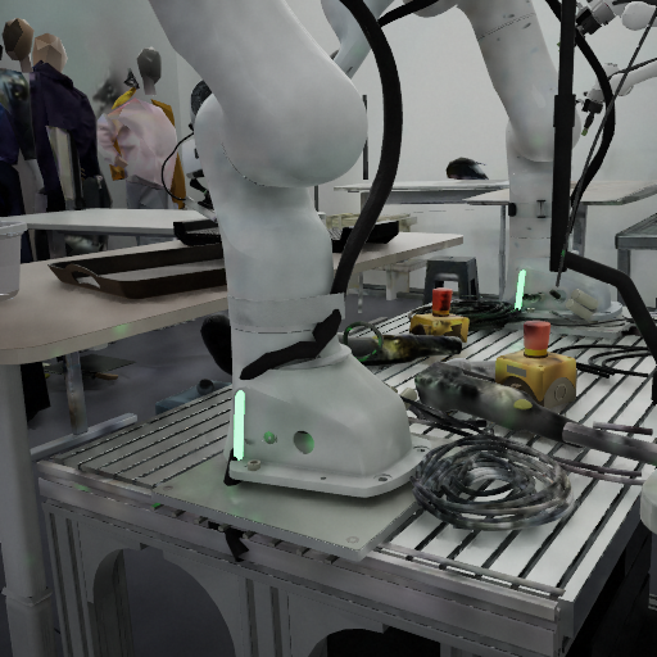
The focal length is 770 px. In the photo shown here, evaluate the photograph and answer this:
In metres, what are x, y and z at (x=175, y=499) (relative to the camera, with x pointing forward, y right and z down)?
(0.751, -0.149, 0.167)

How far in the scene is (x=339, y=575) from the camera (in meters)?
0.67

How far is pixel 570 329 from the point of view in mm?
1351

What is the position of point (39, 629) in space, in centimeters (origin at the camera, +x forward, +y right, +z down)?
(120.2, -45.0, 46.8)

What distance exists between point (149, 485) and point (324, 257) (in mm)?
302

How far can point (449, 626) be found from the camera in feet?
2.06

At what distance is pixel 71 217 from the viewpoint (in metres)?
2.70

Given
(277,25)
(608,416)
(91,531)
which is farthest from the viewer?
(608,416)

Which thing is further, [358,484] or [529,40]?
[529,40]

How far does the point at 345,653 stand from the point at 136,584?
1005 mm

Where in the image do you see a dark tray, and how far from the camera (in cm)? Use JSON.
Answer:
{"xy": [196, 264], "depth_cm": 139.6}

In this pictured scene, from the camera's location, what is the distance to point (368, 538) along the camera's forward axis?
657 mm

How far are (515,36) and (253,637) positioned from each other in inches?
42.30

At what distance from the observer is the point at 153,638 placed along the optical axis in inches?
70.40

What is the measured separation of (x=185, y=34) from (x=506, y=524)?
1.660 feet

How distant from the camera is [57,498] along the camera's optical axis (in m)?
0.88

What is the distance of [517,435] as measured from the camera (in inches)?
35.62

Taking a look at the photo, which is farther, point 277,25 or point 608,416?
point 608,416
